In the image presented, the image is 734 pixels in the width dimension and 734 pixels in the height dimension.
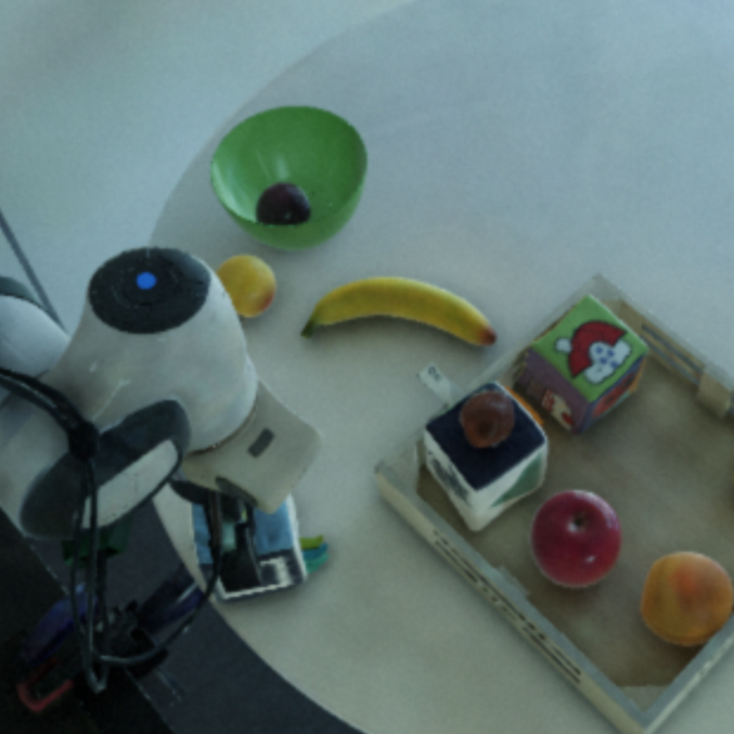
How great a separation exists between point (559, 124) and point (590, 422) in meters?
0.370

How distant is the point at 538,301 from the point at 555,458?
16.9 centimetres

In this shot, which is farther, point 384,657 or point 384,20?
point 384,20

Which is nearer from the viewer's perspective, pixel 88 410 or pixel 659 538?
pixel 88 410

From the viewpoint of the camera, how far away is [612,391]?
1.059 metres

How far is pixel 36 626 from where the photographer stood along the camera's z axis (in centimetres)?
109.7

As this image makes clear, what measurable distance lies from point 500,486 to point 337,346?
0.814ft

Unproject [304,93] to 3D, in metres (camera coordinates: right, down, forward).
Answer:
(-0.070, -0.303, 1.344)

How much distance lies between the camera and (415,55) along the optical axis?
135.9 cm

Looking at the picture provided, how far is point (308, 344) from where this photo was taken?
1.179 metres

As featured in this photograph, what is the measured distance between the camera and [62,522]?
730mm

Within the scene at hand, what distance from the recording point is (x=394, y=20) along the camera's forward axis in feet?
4.563

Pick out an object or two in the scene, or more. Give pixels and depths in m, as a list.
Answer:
- orange fruit [694,614]: 0.943 m
- yellow banana [406,297]: 1.149 m
- green bowl [245,166]: 1.243 m
- red apple [571,548]: 0.974 m
- colorful block [604,368]: 1.037 m

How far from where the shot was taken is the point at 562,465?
42.77 inches

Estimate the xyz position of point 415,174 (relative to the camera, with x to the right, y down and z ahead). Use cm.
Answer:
(5.1, -20.3, 127.3)

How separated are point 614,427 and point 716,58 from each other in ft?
1.591

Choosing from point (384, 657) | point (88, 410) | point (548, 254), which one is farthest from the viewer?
point (548, 254)

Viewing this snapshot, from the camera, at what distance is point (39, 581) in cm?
116.0
